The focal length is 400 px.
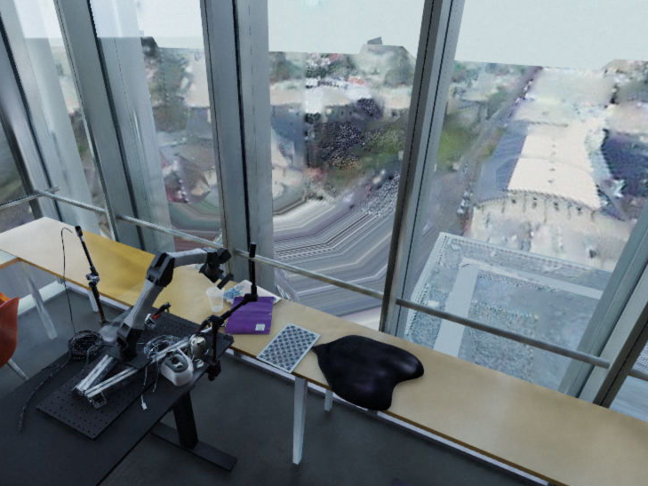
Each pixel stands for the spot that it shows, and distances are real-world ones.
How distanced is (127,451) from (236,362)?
1.493m

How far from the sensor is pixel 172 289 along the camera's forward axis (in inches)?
92.78

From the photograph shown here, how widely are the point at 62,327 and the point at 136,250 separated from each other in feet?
3.371

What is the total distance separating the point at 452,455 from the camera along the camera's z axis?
7.527ft

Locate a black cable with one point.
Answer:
[75, 350]

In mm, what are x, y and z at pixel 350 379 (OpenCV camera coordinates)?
(118, 611, 1764)

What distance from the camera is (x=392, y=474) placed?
218.3 centimetres

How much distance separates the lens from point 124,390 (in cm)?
156.1

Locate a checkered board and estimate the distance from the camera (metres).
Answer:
(284, 343), 1.989 metres

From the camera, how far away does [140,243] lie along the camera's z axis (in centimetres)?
305.6

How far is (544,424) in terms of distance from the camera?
1.651m

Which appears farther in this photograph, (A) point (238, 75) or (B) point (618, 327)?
(A) point (238, 75)

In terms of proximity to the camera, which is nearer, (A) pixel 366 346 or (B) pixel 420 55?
(B) pixel 420 55

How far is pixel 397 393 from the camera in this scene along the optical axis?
1758 millimetres

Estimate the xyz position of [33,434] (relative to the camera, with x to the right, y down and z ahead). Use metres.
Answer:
(-1.033, 0.682, 1.397)

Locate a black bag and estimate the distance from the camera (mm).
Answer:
[363, 369], 1815 mm

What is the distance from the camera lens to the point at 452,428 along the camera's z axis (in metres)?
1.614

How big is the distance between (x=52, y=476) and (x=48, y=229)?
86.11 inches

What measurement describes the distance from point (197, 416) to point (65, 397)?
3.487 ft
